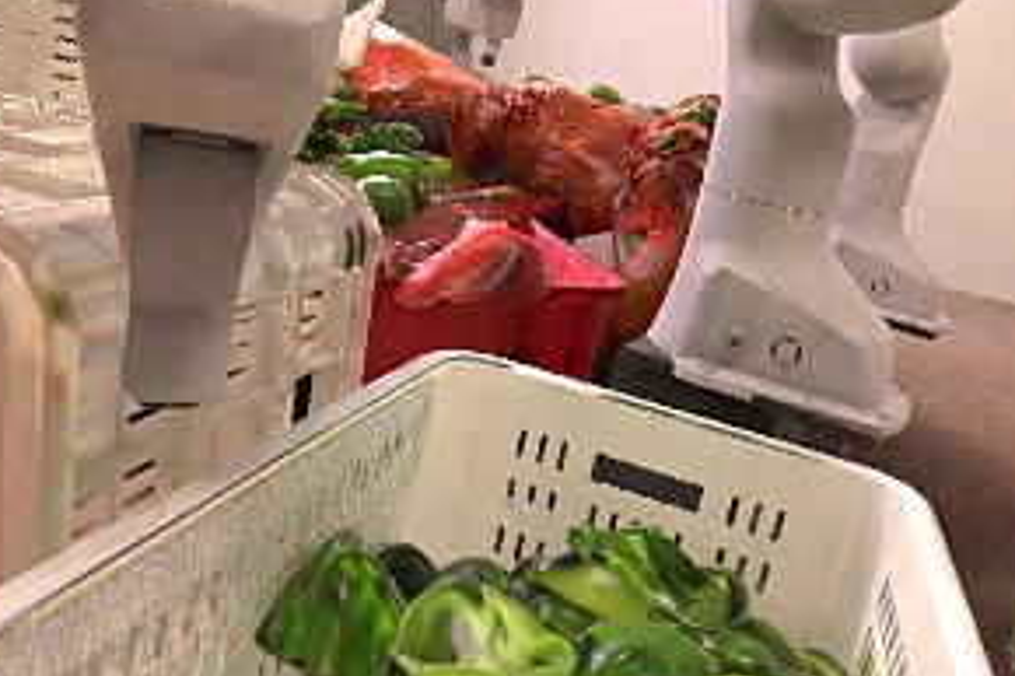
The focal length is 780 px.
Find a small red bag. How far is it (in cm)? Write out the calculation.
Pixel: (439, 281)
Opposite edges: (381, 266), (546, 266)
Size in the image = 546 - 381 = 165 px
True size ≈ 16.2 cm
Distance from the camera = focal length · true size / size in the image = 780 · 16.2 / 165 = 76.6 cm
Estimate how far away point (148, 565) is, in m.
0.31
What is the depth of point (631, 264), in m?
1.30
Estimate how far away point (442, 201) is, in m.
1.18
